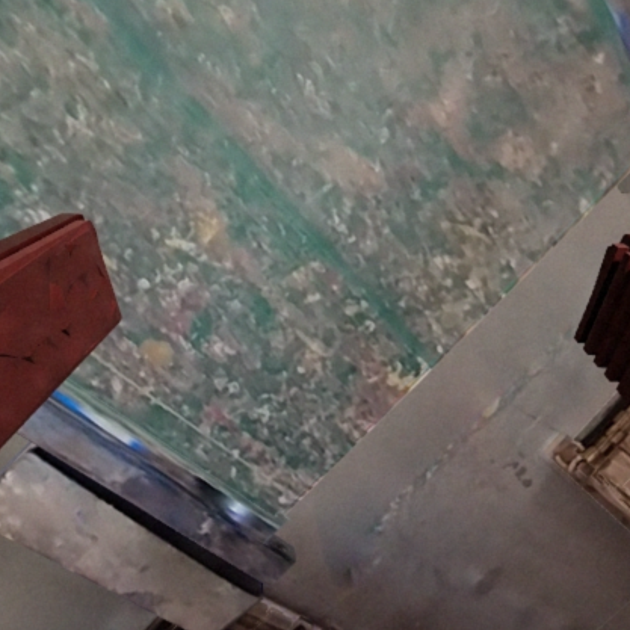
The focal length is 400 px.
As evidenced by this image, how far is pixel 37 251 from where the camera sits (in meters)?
0.064

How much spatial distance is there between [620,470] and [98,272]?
177.5 centimetres

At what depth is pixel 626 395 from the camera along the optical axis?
6.2 centimetres

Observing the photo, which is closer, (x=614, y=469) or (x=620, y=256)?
(x=620, y=256)

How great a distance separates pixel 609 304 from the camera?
0.224ft

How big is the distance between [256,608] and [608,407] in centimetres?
151.0

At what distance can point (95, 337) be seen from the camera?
0.257 ft

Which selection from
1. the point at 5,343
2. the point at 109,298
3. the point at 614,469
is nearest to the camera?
the point at 5,343

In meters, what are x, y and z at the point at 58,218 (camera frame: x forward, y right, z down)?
(0.075, -0.045, -0.017)

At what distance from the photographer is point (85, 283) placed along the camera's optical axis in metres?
0.075

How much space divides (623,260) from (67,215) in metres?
0.097

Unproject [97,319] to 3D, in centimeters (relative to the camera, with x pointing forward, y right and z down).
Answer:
(7.9, -4.0, 0.1)

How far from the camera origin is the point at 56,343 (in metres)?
0.068

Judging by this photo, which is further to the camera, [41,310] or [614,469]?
[614,469]

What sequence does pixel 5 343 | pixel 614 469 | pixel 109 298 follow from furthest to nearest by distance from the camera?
pixel 614 469 → pixel 109 298 → pixel 5 343

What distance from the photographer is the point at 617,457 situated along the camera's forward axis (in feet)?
4.318

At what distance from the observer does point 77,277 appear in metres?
0.073

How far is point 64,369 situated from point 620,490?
6.133 feet

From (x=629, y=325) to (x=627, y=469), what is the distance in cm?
174.7

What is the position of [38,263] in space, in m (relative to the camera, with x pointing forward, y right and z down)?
(0.064, -0.041, -0.007)

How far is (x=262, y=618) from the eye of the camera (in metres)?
1.365

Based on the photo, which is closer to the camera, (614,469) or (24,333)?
(24,333)
